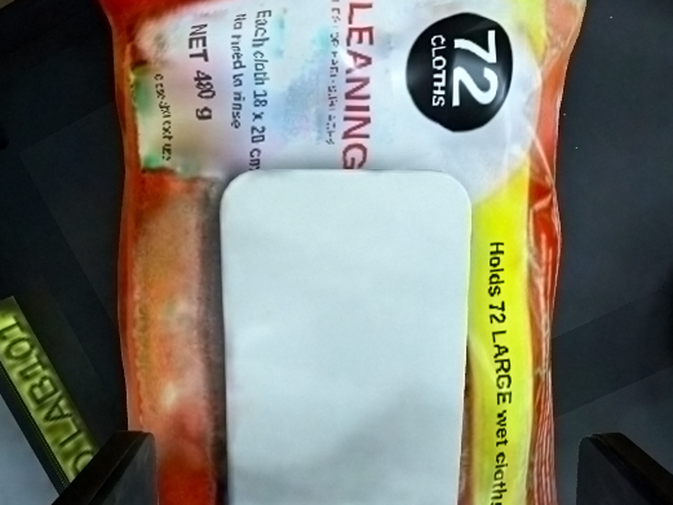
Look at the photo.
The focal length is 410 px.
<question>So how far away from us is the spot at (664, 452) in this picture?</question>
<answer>Maybe 17.1 centimeters.</answer>
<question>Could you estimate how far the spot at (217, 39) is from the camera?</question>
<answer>Close to 10.6 centimeters.</answer>
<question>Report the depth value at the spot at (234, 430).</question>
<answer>It's about 11.6 centimeters away.</answer>
